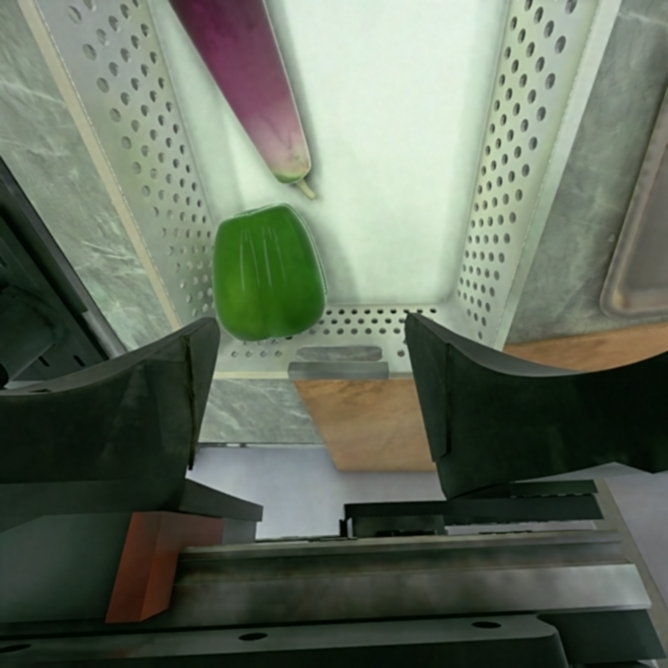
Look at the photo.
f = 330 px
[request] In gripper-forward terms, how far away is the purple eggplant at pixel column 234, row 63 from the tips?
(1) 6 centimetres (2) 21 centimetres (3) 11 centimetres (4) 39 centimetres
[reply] 3
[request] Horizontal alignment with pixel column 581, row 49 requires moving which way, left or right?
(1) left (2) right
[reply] 2
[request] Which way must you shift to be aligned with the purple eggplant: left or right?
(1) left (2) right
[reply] 1
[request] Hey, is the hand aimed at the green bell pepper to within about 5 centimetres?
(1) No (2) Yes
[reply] 2
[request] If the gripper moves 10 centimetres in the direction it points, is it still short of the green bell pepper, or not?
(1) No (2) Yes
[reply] 1
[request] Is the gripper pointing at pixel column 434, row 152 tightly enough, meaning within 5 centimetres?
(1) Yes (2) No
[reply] 2
